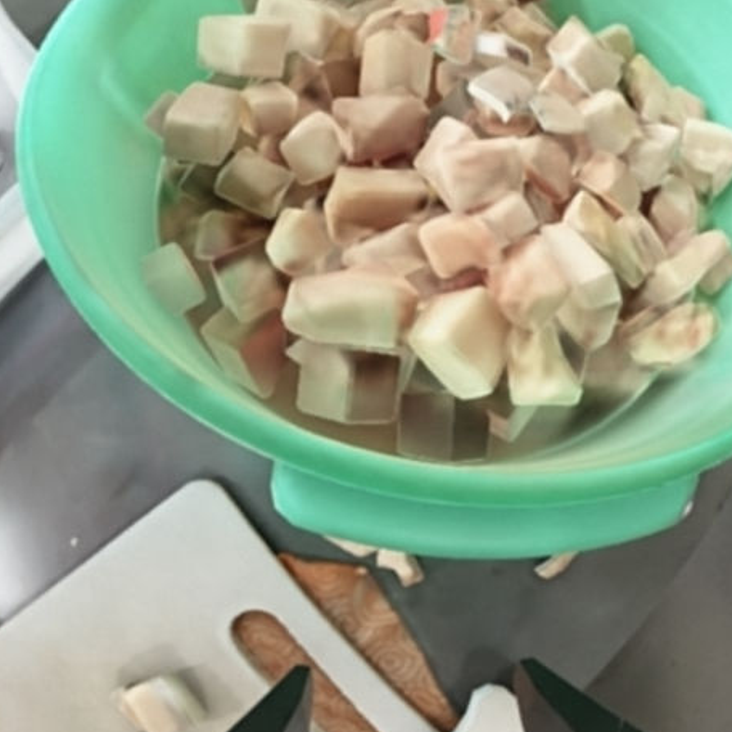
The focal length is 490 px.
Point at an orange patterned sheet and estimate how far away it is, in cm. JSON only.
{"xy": [387, 647], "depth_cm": 19.2}
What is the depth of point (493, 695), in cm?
17.2
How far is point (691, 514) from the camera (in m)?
0.217
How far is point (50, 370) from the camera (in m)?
0.229
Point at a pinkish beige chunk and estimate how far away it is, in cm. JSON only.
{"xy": [451, 37], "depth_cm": 16.1}
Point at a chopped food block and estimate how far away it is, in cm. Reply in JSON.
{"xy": [371, 289], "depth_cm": 12.0}
